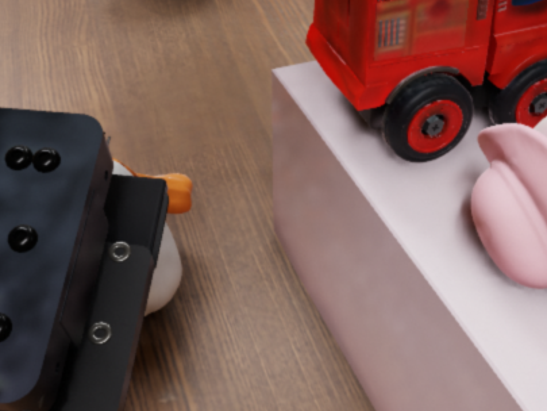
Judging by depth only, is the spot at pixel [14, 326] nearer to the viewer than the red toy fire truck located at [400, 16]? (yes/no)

yes

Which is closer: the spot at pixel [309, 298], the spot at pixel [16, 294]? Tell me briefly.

Should be the spot at pixel [16, 294].

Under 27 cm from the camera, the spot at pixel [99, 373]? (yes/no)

yes

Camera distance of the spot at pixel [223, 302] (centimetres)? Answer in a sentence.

The depth is 35.8 cm.

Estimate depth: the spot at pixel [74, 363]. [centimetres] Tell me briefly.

Around 16.9 cm.

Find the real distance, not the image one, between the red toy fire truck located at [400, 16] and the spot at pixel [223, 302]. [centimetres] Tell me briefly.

~16.3 cm

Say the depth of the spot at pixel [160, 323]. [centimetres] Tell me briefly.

Close to 34.8 cm.

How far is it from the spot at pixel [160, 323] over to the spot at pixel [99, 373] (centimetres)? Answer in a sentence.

It's about 18.2 cm.

